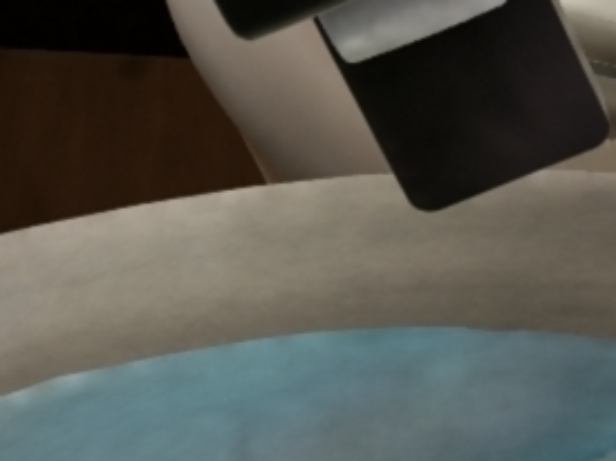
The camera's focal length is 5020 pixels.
depth of pixel <68, 155>
A. 4.32 meters
B. 2.20 meters
C. 8.51 meters
D. 16.74 meters
B

depth of pixel <614, 133>
A. 5.47 meters
B. 1.37 meters
C. 10.93 meters
D. 2.74 meters
B

depth of pixel <90, 162>
A. 1.15 meters
B. 2.19 meters
B

depth of pixel <310, 99>
A. 1.46 meters
B. 0.87 meters
C. 0.52 meters
A

depth of pixel <493, 354>
A. 0.66 meters
B. 1.16 meters
A

depth of pixel <16, 168>
A. 2.19 meters
B. 4.59 meters
A

What depth does the camera see pixel <348, 433> at?
A. 0.64 meters
B. 1.40 meters
C. 2.07 meters
D. 0.94 meters
A

How far do you reckon pixel <348, 433> is from pixel <614, 133>?
A. 0.36 meters
B. 0.18 meters
C. 0.09 meters
D. 0.74 meters
D

